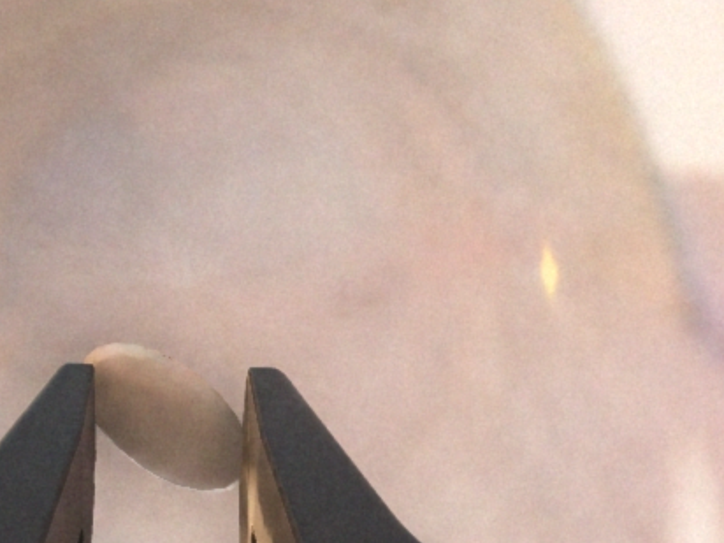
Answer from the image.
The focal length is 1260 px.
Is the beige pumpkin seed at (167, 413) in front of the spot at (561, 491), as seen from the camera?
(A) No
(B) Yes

B

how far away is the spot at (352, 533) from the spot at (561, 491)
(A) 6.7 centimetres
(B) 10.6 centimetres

A

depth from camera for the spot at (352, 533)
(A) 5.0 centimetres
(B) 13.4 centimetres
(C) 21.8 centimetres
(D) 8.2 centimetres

D

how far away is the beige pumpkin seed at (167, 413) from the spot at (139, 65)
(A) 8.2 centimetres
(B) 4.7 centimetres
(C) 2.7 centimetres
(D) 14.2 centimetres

B

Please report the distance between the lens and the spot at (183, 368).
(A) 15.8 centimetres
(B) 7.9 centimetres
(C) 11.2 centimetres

C

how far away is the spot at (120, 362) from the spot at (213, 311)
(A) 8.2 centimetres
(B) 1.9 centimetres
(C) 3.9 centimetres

C

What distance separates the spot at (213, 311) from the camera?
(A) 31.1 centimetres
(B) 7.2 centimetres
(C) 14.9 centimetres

C

